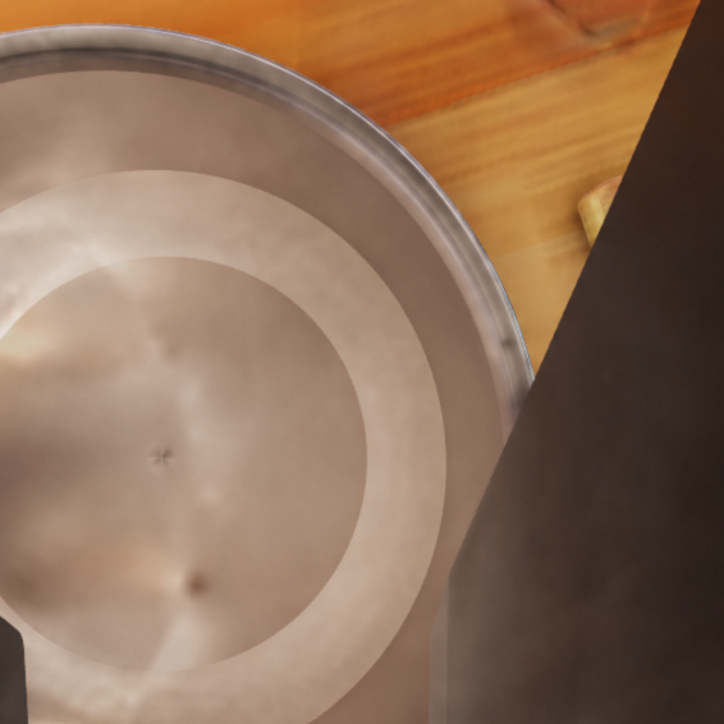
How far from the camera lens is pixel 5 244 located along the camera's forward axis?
14.4 centimetres

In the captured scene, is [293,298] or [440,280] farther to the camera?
[293,298]

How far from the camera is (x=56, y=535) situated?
5.69 inches

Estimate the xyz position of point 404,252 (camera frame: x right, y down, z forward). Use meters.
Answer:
(0.006, -0.016, 0.122)

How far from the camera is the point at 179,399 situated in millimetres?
147

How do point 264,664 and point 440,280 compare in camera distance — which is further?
point 264,664

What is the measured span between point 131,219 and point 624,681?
133mm

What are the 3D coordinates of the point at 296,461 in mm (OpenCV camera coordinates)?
(-12, 18, 146)

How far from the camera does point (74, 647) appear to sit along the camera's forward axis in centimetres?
14.3

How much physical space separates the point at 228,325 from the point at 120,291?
0.021m

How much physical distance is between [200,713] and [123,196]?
3.60 inches

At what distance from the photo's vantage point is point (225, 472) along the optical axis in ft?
0.478

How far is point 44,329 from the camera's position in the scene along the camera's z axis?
147mm

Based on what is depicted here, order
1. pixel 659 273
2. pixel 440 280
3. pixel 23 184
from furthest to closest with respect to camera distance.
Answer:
pixel 23 184 → pixel 440 280 → pixel 659 273

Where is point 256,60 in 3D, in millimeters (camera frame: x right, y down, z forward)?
(-14, -39, 104)

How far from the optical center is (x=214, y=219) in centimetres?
14.7

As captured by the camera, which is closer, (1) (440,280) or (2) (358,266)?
(1) (440,280)

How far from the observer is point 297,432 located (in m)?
0.147

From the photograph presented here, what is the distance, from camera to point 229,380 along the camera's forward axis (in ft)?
0.483

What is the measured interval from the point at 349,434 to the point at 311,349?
0.017m

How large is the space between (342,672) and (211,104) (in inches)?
3.68

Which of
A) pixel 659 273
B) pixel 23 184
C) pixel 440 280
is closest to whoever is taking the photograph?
pixel 659 273

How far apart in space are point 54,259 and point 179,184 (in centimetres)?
2.8
